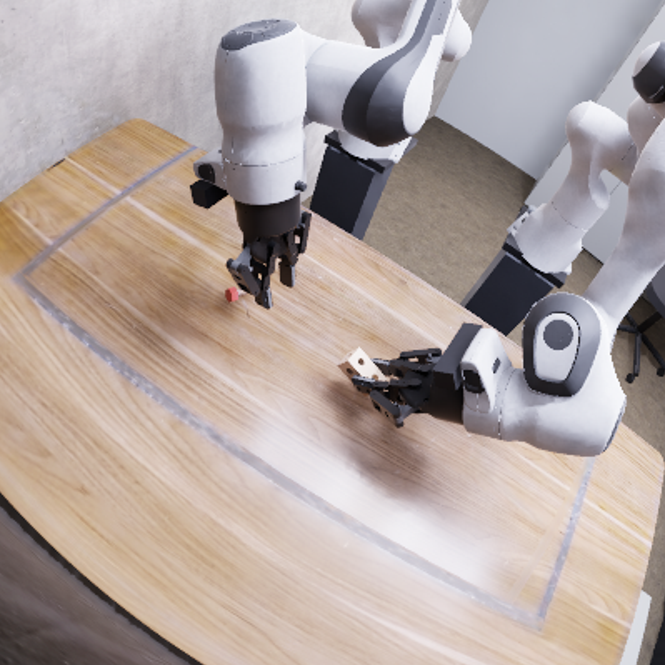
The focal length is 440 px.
Guess how far point (309, 130) is from the lens. I need it in cm. No need to be exact. Answer in JSON.
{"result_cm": 175}
quick check: point (170, 102) or point (280, 30) closer to cam? Answer in JSON.
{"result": "point (280, 30)"}
Does the camera see point (267, 372) from a shorter distance than point (617, 392)? Answer in JSON.
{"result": false}
I'd like the distance from the camera to point (247, 185). I need it in cm. No need to be exact. Answer in JSON.
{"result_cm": 42}
What is the distance between point (170, 102) and point (200, 514), measured point to point? I need it in cm. No need to be exact. Answer in JSON.
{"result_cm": 101}
Find the distance between point (309, 130) and point (247, 185). I need it in cm. No need to be exact. Answer in JSON.
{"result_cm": 151}
